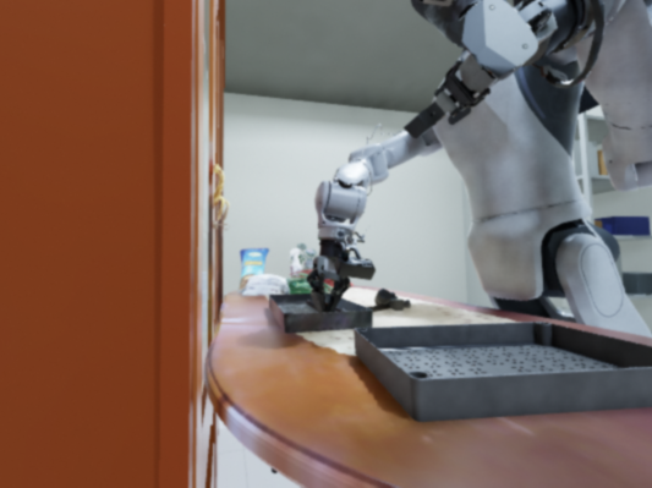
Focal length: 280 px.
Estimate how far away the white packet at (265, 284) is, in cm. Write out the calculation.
Real size: about 15.4 cm
Endpoints: (245, 284), (288, 284)
Apparent size = 288 - 245 = 43 px
Distance = focal length * real size / apparent size = 280 * 15.4 / 43 = 100.3 cm
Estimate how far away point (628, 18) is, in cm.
27.9
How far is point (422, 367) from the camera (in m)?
0.322
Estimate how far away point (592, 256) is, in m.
0.592
